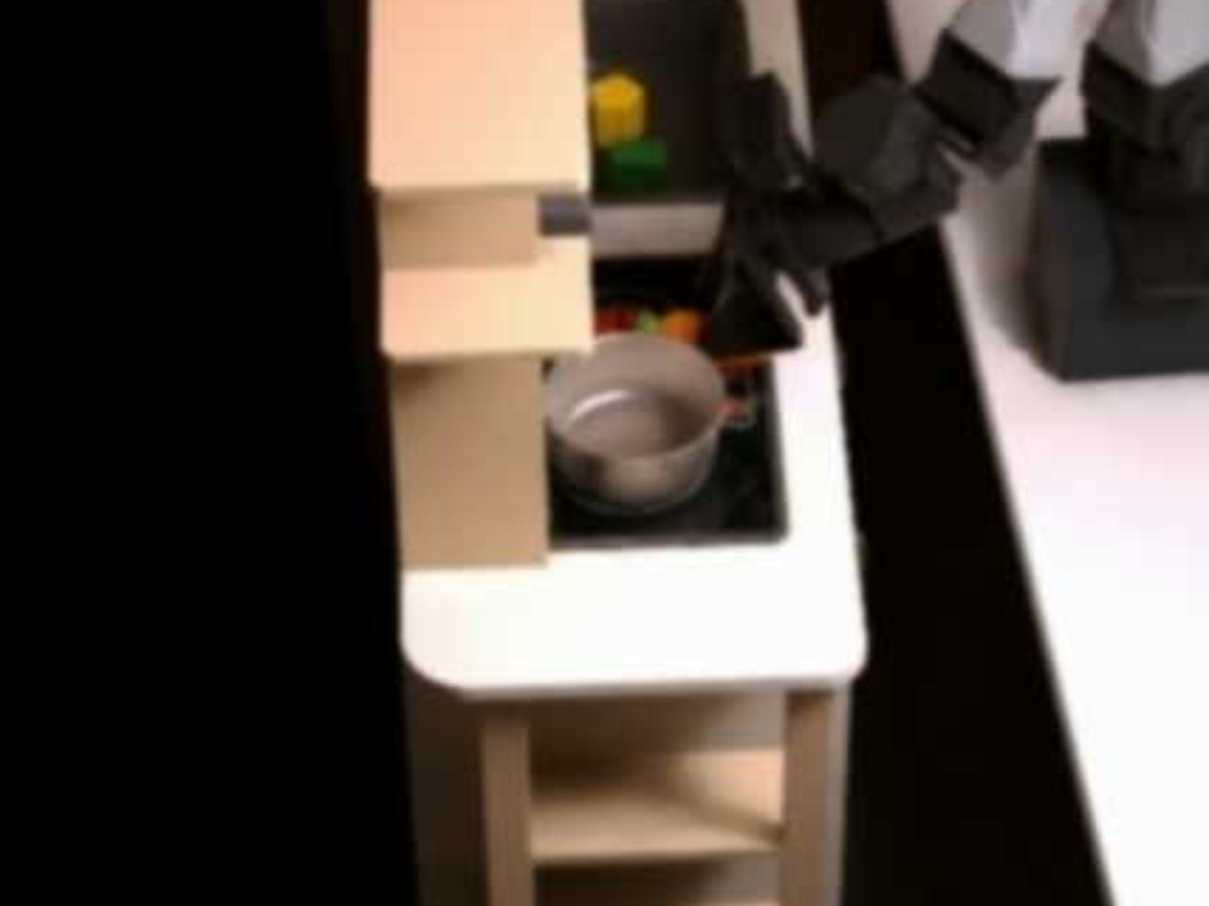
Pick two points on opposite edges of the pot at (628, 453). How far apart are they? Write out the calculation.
True span ≈ 12.4 cm
Opposite edges: (553, 364), (709, 465)
Span in the image = √((709 − 553)² + (465 − 364)²) = 186 px
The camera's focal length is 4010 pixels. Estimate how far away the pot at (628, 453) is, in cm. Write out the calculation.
Depth = focal length × true span / span in the image = 4010 × 12.4 / 186 = 267.3 cm
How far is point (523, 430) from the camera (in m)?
2.519
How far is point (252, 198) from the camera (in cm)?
370.3
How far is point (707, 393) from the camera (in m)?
2.672
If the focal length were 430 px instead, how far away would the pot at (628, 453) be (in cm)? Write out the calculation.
Depth = focal length × true span / span in the image = 430 × 12.4 / 186 = 28.7 cm
